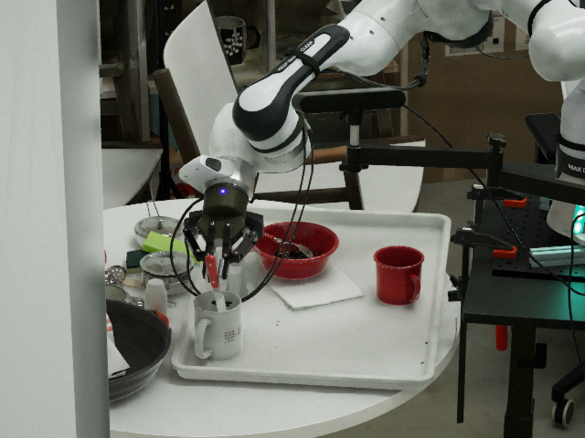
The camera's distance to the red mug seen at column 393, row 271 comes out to 4.02 m.
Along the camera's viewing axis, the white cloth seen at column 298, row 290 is 4.10 m out.
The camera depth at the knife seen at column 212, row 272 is 3.77 m.
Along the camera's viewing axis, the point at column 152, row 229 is 4.28 m out.
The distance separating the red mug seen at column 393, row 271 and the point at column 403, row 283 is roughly 0.03 m.
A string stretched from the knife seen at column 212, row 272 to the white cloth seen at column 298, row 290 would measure 0.37 m.
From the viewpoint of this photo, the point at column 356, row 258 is 4.23 m away.
